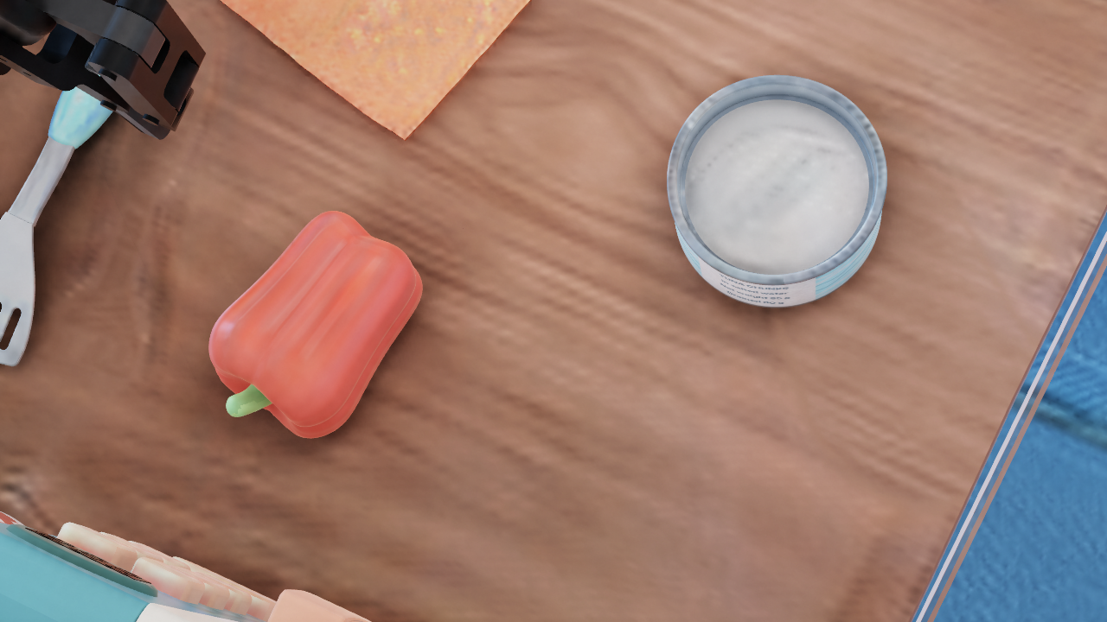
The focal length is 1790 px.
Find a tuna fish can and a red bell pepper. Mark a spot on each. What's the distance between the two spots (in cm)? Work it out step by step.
Tuna fish can: pixel (811, 214), depth ≈ 53.5 cm
Red bell pepper: pixel (351, 317), depth ≈ 53.2 cm
Difference across the image ≈ 14.1 cm
Depth difference = 53.5 − 53.2 = 0.3 cm
Total distance = √(difference across the image² + depth difference²) = √(14.1² + 0.3²) = 14.1 cm
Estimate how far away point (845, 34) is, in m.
0.573
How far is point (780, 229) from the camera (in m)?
0.535
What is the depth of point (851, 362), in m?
0.547
